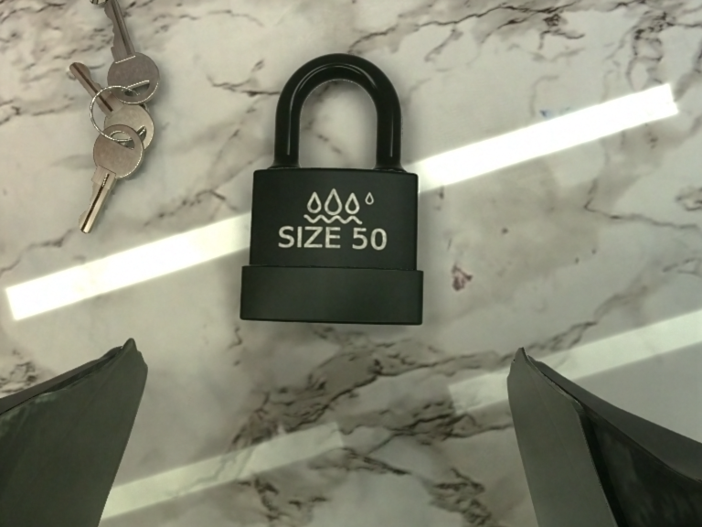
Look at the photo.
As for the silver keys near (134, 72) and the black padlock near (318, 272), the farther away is the silver keys.
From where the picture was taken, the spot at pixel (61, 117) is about 20 cm away.
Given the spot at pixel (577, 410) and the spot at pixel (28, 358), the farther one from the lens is the spot at pixel (28, 358).
